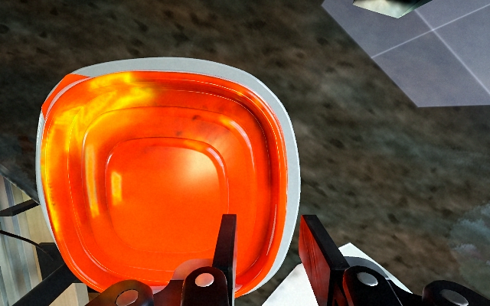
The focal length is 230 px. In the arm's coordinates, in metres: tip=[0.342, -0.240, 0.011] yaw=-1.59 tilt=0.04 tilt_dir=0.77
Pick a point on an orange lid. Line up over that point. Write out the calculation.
Orange lid: pixel (141, 142)
Spot straight below the gripper: (263, 198)
Offset right in the picture ≈ -0.076 m
Offset up in the picture ≈ 0.040 m
Picture right, in the arm's axes = (cos(yaw), sin(yaw)) = (cos(-1.59), sin(-1.59)) = (-0.019, -1.000)
Picture up, in the arm's axes = (-sin(yaw), cos(yaw)) = (1.000, -0.019)
Move = offset right × picture right + offset up × picture up = -0.076 × (-0.019, -1.000) + 0.040 × (1.000, -0.019) = (0.041, 0.075) m
Goal = tip + move = (0.342, -0.240) + (0.041, 0.075) = (0.383, -0.165) m
Distance to move = √(0.041² + 0.075²) = 0.085 m
Lined up before the move (within 0.02 m)? 0.085 ≥ 0.02, so no
